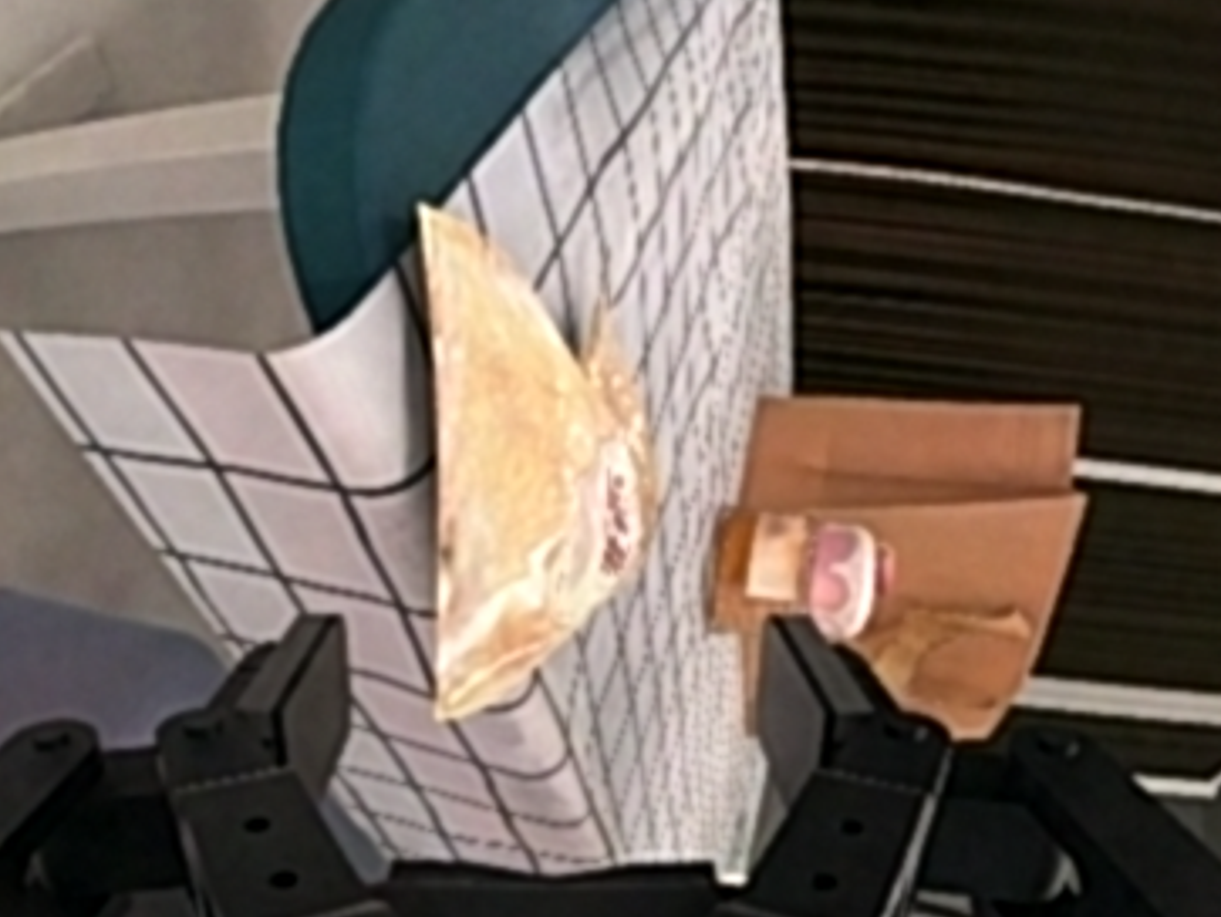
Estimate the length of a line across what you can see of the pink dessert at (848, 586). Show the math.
Actual size ≈ 7.0 cm
Endpoints: (841, 636), (857, 526)
Size in the image = √((857 - 841)² + (636 - 526)²) = 111 px
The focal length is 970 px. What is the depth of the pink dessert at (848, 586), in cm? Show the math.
Depth = focal length · actual size / size in the image = 970 · 7.0 / 111 = 61.2 cm
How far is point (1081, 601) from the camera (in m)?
1.50
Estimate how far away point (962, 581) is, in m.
0.72
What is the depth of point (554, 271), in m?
0.27
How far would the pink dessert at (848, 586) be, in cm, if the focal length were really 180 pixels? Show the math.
Depth = focal length · actual size / size in the image = 180 · 7.0 / 111 = 11.4 cm
